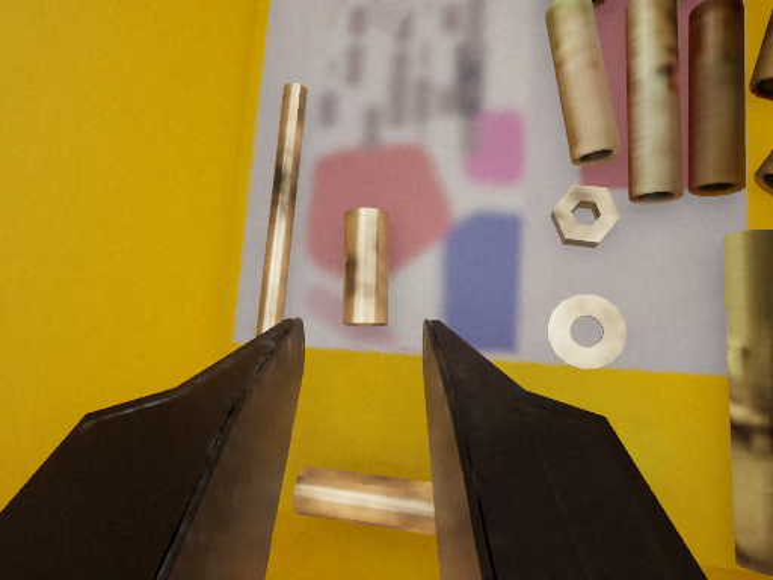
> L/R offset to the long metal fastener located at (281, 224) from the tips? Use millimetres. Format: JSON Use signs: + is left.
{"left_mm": 17}
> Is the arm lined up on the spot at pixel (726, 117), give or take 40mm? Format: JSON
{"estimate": false}
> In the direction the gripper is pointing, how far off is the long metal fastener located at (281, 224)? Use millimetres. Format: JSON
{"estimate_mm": 33}
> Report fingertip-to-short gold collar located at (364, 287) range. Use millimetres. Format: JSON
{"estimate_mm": 21}
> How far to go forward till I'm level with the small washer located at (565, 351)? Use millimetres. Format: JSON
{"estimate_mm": 15}
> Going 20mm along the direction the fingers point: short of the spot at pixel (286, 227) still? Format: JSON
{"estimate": true}
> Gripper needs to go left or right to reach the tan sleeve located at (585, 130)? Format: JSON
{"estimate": "right"}
